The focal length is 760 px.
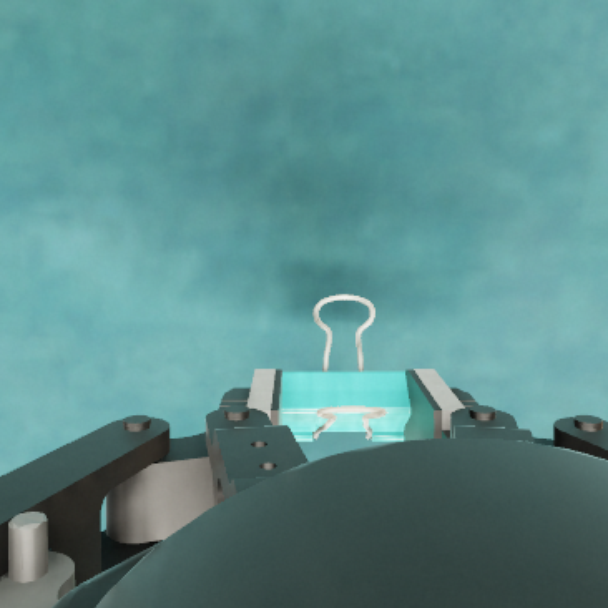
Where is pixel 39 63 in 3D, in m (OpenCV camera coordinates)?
(-0.072, -0.066, 0.201)

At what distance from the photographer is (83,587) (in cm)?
9.2

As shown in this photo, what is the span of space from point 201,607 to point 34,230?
192mm

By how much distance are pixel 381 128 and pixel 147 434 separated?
112 millimetres

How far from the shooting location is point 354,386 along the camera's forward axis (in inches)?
7.54

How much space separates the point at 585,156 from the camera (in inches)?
8.46

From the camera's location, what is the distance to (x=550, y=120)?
21.0cm

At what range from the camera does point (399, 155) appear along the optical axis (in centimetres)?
21.3

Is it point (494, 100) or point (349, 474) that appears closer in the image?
point (349, 474)

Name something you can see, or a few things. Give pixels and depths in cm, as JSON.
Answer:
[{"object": "teal binder clip", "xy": [336, 409], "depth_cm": 16.7}]

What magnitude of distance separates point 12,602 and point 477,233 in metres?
0.162

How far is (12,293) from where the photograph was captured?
0.229m

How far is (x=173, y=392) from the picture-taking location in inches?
9.61

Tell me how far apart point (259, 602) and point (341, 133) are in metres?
0.179

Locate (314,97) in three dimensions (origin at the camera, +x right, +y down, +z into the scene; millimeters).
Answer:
(3, -57, 206)

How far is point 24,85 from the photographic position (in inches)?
7.99
